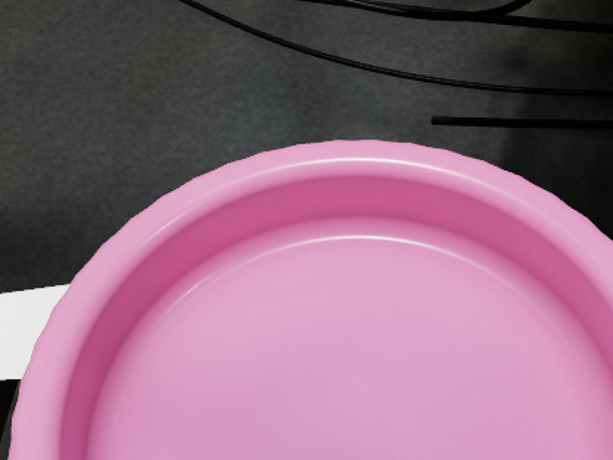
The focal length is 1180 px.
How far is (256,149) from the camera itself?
110.5 cm

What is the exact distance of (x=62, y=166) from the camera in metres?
1.098

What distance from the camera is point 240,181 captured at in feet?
0.332

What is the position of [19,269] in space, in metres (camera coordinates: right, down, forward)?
(-0.251, 0.034, 1.038)

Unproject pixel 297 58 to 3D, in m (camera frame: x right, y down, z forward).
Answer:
(-0.009, -0.171, 1.166)

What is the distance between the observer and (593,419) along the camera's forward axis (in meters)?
0.093

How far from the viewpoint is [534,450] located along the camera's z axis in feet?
0.302

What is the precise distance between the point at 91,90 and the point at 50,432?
3.570 ft

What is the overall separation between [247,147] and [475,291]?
1011 mm

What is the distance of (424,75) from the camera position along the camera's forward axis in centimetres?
114.2

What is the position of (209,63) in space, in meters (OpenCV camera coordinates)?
(-0.096, -0.165, 1.164)

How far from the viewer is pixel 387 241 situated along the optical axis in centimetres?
10.5

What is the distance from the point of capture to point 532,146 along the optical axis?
110.1cm

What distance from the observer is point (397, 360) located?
0.097 metres
